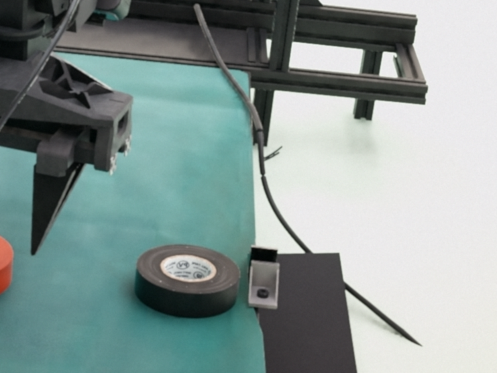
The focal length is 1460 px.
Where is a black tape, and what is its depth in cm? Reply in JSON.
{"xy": [208, 278], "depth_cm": 97.0}
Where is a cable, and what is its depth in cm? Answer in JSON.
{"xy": [260, 143], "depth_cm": 123.6}
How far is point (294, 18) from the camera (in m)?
1.389
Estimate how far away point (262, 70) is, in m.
1.409
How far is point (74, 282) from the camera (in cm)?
98.5
